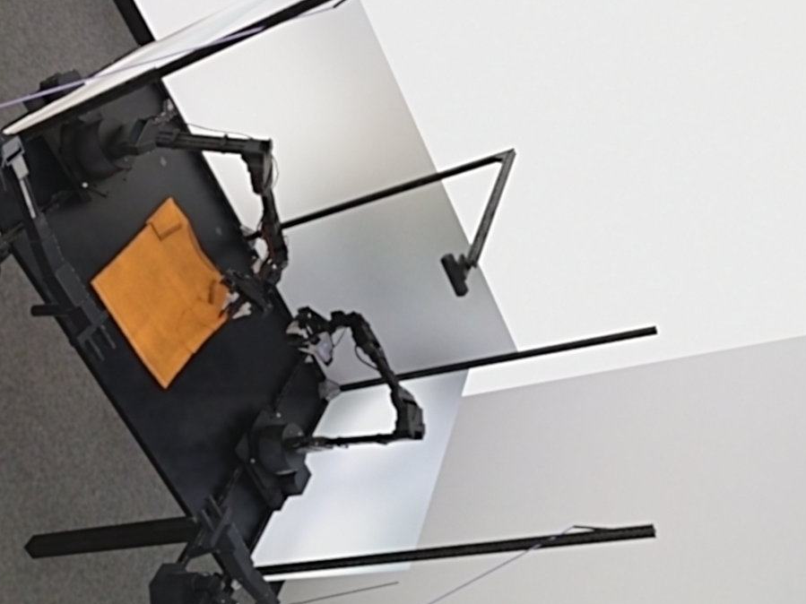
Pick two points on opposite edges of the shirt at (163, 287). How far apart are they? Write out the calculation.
Physical size ≈ 31.7 cm
Edges: (132, 241), (201, 344)
Size in pixels = √((201 − 132)² + (344 − 241)²) = 124 px
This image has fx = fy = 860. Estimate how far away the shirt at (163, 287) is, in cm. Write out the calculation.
Depth = focal length × physical size / size in pixels = 860 × 31.7 / 124 = 219.9 cm
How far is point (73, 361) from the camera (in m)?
2.859
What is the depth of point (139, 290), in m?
2.101
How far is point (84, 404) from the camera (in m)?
2.856
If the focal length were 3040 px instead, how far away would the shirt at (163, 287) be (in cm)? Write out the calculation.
Depth = focal length × physical size / size in pixels = 3040 × 31.7 / 124 = 777.2 cm
